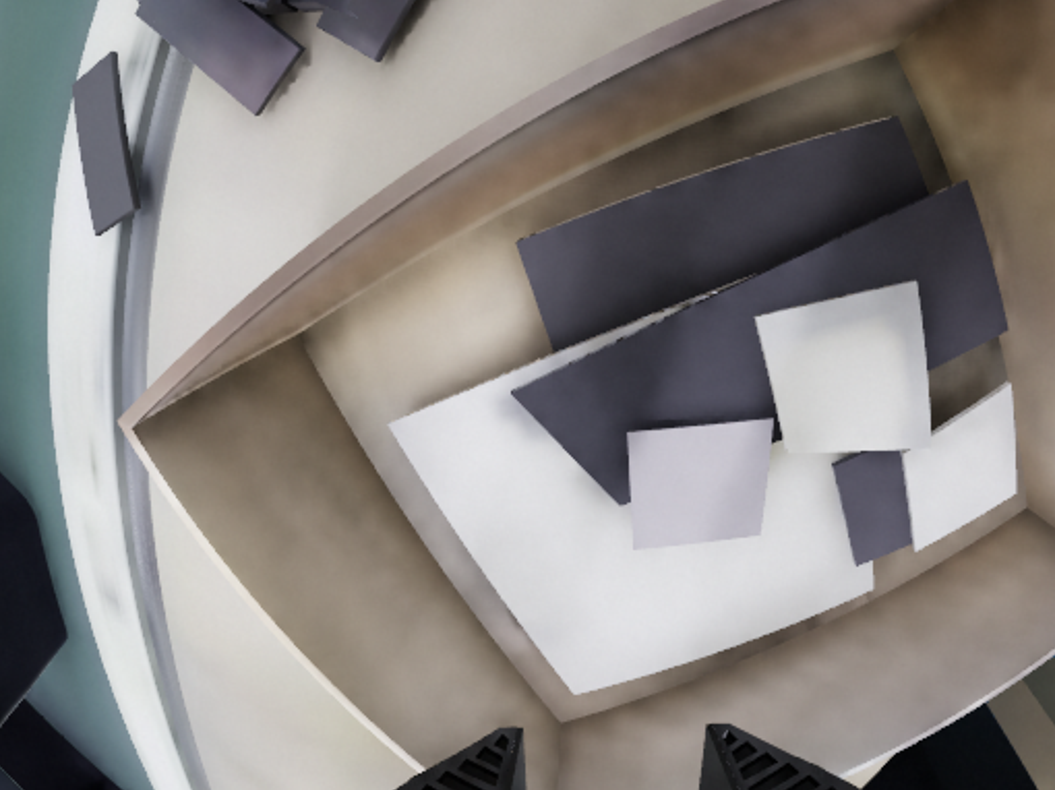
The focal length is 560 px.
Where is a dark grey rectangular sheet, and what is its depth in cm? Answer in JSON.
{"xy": [735, 249], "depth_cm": 13.3}
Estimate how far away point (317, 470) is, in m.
0.138
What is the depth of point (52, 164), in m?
0.151
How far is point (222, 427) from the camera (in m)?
0.108
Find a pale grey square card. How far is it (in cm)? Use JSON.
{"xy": [689, 478], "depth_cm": 14.6}
